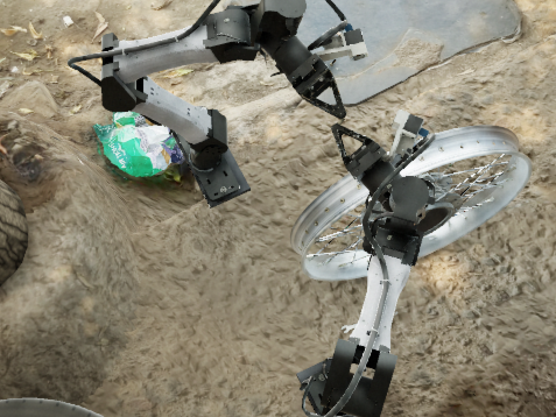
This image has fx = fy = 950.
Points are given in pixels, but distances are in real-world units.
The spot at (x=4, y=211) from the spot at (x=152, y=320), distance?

The spot at (x=4, y=211) and the spot at (x=152, y=320) are 0.4 metres apart.

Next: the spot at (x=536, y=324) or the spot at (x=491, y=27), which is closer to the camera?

Depth-wise, of the spot at (x=536, y=324) and the spot at (x=491, y=27), the nearer is the spot at (x=536, y=324).

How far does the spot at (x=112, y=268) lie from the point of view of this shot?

Seen from the camera, the spot at (x=112, y=268) lies at a depth of 2.0 metres.

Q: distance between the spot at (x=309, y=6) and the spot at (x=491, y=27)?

The 3D distance between the spot at (x=309, y=6) and the spot at (x=491, y=27) comes to 0.5 metres.

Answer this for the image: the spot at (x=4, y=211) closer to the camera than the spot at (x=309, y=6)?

Yep.

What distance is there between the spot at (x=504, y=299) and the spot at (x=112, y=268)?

The spot at (x=504, y=299) and the spot at (x=112, y=268) are 0.8 metres apart.

